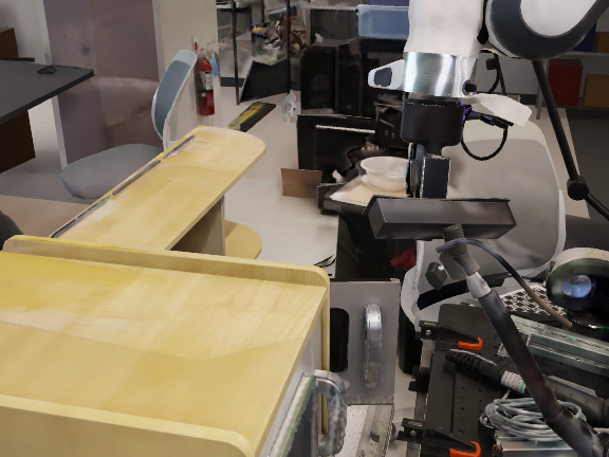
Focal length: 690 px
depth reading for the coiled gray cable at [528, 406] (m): 0.961
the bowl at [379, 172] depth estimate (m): 2.494
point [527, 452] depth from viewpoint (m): 0.846
